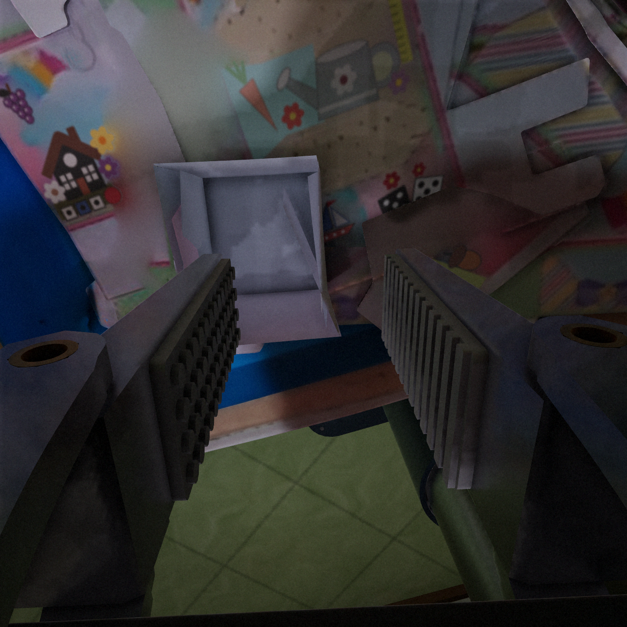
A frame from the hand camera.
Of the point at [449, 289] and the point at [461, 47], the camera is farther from the point at [461, 47].
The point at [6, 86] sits 6.4 inches from the camera.
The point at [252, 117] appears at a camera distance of 6.7 inches.
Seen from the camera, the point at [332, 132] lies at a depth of 6.8 inches.
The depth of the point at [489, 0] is 6.3 inches.
